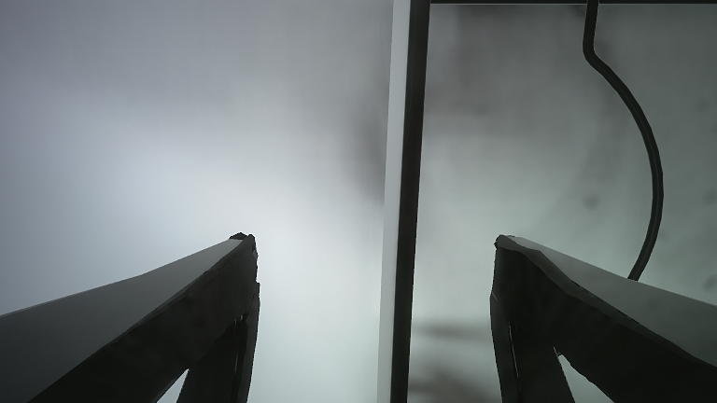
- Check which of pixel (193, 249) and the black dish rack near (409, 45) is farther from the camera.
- Pixel (193, 249)
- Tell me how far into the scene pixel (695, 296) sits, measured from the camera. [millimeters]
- Roughly 164 mm
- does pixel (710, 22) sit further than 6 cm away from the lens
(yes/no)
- Yes
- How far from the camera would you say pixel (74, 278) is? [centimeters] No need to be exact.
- Roughly 16 cm
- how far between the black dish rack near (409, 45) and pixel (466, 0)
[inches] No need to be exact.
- Roughly 2 in
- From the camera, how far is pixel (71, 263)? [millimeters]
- Roughly 164 mm
